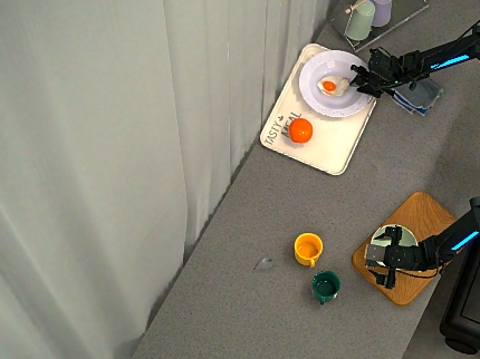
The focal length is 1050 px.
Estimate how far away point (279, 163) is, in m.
3.106
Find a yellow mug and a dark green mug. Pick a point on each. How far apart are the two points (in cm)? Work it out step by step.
Yellow mug: pixel (305, 252), depth ≈ 300.7 cm
Dark green mug: pixel (320, 281), depth ≈ 297.9 cm
Gap in the image plane ≈ 9.2 cm
Depth gap = 300.7 - 297.9 = 2.8 cm
Total distance = √(gap in the image plane² + depth gap²) = √(9.2² + 2.8²) = 9.6 cm
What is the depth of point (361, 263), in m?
2.997
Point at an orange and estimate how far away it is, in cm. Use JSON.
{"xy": [296, 128], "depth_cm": 307.1}
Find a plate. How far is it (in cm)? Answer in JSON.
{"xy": [313, 94], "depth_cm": 317.0}
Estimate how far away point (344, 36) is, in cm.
325.7
